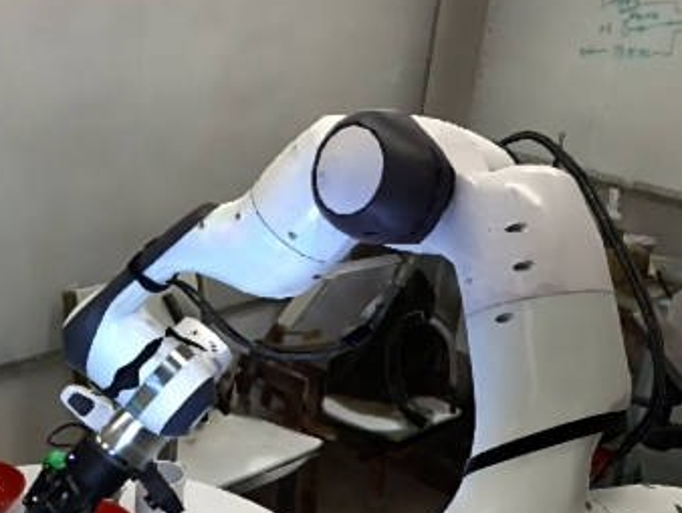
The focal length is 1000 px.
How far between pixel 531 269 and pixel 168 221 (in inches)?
85.73

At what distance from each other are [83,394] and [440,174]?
0.560 metres

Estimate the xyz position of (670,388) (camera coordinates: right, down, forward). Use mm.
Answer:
(400, 163, 1266)

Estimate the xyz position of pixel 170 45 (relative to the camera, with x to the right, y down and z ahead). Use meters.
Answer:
(-0.450, -0.554, 2.650)

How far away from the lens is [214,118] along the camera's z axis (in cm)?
285.0

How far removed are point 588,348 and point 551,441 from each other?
0.237 ft

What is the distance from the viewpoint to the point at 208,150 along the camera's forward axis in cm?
286.6

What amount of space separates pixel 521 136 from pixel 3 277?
1.818 m

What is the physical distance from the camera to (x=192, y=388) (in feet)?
3.403

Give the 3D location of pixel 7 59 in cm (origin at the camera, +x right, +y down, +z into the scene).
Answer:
(-76.9, -45.5, 227.8)

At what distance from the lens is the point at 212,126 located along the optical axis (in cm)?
285.2

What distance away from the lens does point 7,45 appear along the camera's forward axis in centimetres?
226.9

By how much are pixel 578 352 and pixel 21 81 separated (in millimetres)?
1907

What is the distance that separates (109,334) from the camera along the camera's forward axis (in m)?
1.028

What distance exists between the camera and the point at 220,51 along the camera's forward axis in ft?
9.177

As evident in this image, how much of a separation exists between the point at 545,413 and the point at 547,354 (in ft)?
0.135

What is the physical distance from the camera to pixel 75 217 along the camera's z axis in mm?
2556

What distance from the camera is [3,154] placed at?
2.336m
